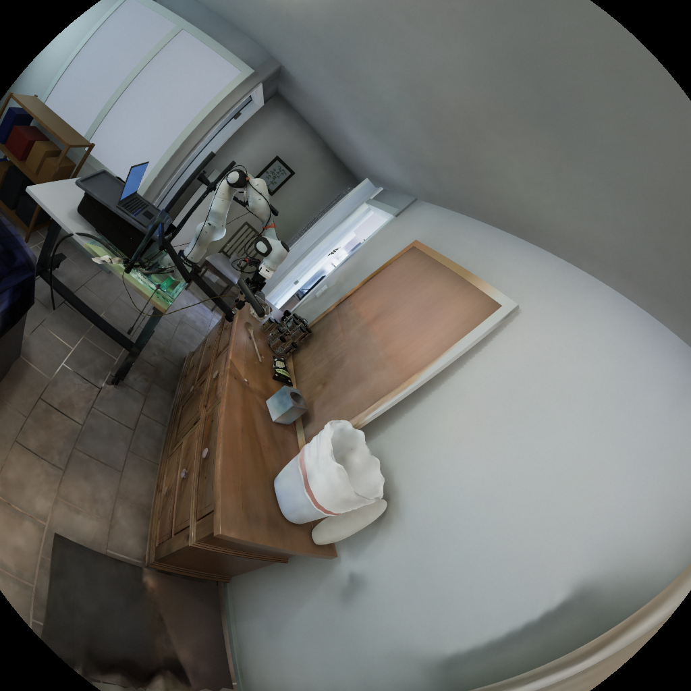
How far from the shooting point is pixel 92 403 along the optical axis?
124.9 cm

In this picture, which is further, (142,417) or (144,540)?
(142,417)

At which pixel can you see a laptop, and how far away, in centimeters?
[134, 205], 118.7 centimeters

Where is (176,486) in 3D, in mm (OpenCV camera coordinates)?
(-788, 656, 1092)

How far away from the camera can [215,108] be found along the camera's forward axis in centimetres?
151.5

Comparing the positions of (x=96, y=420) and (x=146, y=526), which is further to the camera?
(x=96, y=420)

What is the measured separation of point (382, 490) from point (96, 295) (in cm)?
245.1

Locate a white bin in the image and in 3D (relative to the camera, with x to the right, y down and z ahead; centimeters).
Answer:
[339, 455], at (-2.4, 40.7, 102.4)

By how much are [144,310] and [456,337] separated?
247.4cm

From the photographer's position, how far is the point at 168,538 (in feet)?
2.94

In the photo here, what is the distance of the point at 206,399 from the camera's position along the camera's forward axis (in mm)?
1347

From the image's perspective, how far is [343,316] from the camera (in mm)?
1665

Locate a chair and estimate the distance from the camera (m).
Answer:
(220, 268), 2.904 m

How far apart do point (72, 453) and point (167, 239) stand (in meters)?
1.20

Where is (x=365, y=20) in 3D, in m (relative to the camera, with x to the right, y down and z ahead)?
(0.070, -1.147, 0.563)

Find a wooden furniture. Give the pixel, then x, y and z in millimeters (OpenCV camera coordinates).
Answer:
(170,488), at (-846, 692, 1115)

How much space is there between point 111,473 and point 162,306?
0.95 meters

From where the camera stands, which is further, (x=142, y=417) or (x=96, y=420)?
(x=142, y=417)

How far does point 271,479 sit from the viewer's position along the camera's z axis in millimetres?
959

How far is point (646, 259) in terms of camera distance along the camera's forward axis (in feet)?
1.56

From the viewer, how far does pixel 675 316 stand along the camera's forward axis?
1.483ft
